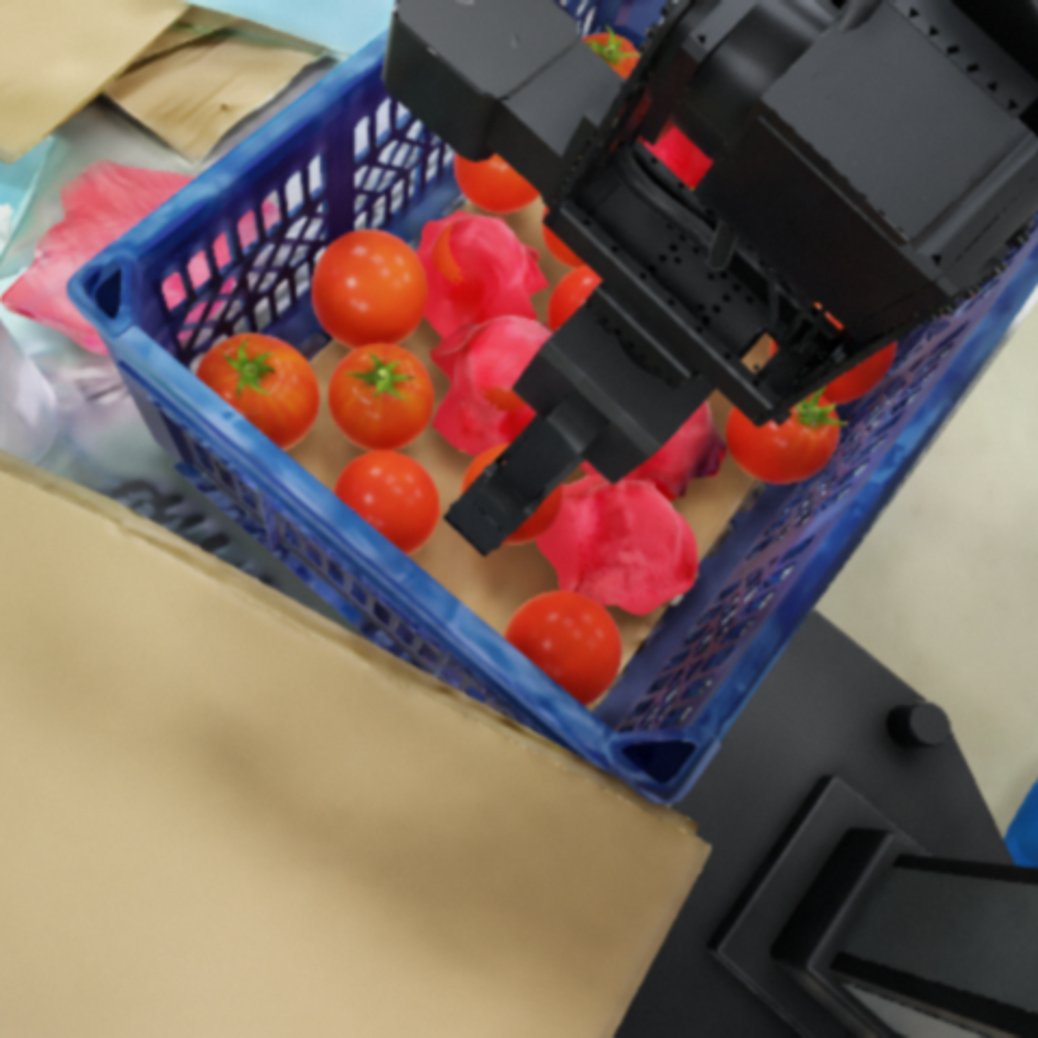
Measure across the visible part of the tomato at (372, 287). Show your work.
Physical size ≈ 6.8 cm
Edge pixels: (311, 294), (425, 282)
Size in pixels = √((425 − 311)² + (294 − 282)²) = 115 px
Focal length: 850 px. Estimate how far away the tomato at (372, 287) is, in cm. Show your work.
Depth = focal length × physical size ÷ size in pixels = 850 × 6.8 ÷ 115 = 50.3 cm
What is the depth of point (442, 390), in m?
0.543
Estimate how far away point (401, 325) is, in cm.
50.6
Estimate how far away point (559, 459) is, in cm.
31.3
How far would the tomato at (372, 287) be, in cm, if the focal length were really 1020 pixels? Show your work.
Depth = focal length × physical size ÷ size in pixels = 1020 × 6.8 ÷ 115 = 60.3 cm
